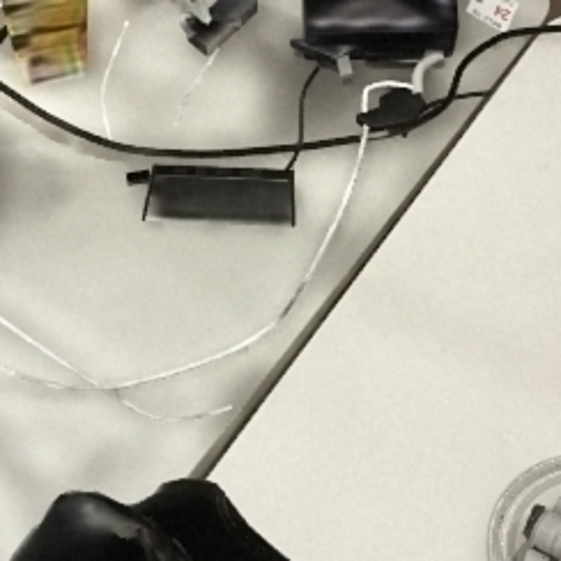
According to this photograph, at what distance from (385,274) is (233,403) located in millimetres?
145

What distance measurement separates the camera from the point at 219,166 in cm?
126.1

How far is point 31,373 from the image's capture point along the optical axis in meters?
1.185

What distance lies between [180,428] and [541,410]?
0.245m

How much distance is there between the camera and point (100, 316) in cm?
120.6

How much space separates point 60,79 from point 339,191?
22.5 cm

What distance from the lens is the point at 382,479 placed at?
115.9cm

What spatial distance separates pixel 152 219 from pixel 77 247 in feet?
0.188

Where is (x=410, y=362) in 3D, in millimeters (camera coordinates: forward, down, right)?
(1197, 56, 89)

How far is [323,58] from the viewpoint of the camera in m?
1.285

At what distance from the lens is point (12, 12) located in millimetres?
1212

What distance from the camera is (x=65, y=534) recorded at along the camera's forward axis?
716 millimetres

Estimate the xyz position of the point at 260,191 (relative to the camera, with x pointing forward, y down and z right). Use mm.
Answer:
(1212, -62, -14)

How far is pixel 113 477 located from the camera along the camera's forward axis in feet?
3.788

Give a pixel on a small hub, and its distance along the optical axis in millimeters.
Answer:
(258,191), 1212 millimeters
